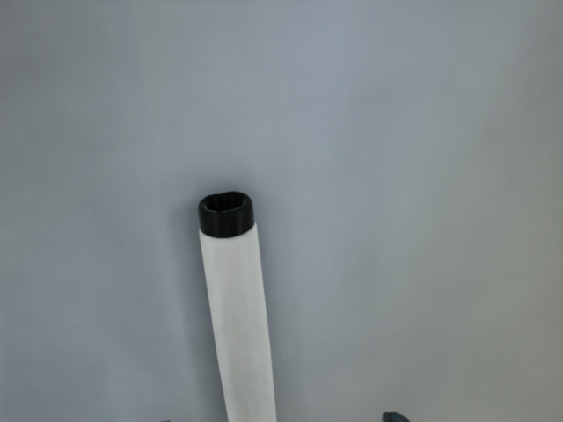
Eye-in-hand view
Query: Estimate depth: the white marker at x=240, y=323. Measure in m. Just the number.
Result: 0.092
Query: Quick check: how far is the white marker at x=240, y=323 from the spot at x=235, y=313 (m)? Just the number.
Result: 0.003
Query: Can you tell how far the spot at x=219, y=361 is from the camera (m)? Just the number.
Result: 0.100
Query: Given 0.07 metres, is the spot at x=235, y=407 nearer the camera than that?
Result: No.
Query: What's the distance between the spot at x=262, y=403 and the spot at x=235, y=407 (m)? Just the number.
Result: 0.006
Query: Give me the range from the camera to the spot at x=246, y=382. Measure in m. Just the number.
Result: 0.099
